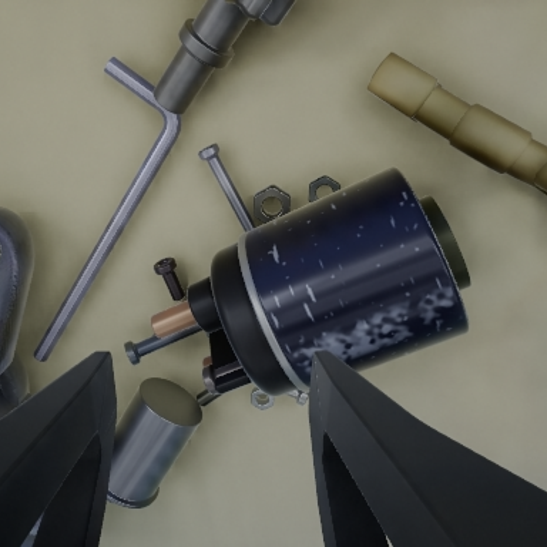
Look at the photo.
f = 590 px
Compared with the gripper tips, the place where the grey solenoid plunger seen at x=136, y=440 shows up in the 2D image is lower.
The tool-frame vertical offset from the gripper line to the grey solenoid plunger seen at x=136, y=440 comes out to 73 mm down.
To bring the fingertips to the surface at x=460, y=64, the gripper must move 70 mm to the right, 40 mm up and 90 mm forward.
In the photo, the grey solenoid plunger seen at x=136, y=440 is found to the left of the gripper.
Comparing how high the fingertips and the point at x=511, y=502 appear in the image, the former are higher.
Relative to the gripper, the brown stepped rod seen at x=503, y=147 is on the right.
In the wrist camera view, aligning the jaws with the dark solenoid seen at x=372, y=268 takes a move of 38 mm to the right and 2 mm up.
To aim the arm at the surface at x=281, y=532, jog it 25 mm to the right and 129 mm down.
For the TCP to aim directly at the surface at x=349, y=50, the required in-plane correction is 39 mm to the right and 43 mm up.
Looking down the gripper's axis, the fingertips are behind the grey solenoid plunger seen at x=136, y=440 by 57 mm.
